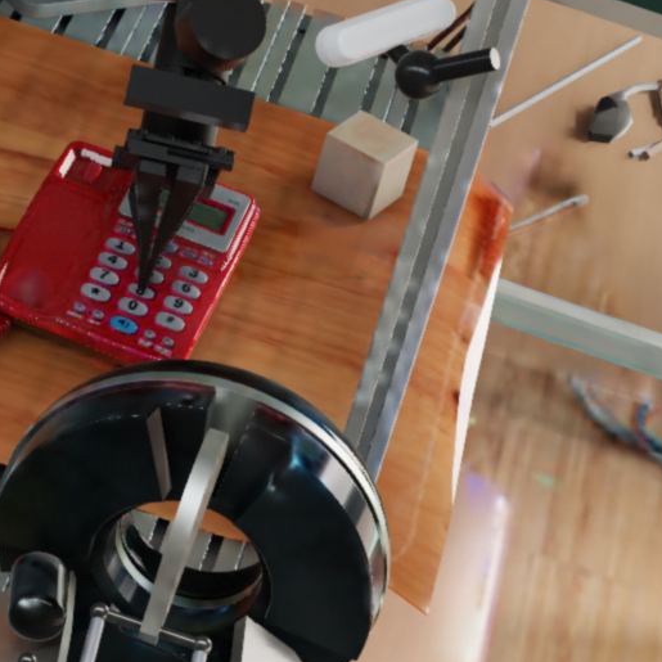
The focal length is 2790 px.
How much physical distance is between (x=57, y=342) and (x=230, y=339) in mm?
141

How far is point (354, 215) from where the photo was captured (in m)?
2.360

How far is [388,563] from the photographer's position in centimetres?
172.3

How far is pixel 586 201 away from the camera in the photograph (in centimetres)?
395.0

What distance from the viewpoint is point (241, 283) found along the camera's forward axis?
2237 millimetres

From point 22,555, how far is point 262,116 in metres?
0.831

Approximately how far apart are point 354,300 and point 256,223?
11.7 cm

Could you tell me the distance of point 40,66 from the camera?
7.971 feet

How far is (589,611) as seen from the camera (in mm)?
3225

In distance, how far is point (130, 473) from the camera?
167.6 cm

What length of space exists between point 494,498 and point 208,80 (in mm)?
1366

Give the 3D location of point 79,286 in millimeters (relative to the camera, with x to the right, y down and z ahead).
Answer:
(-190, -34, 2112)

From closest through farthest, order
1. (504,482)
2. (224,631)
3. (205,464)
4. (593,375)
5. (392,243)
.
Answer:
(205,464) → (224,631) → (392,243) → (504,482) → (593,375)

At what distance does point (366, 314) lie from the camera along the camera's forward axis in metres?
2.246

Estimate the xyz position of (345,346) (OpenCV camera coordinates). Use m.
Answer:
(0.011, 0.012, 2.202)

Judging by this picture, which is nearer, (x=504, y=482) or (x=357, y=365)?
(x=357, y=365)

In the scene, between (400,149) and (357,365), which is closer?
(357,365)
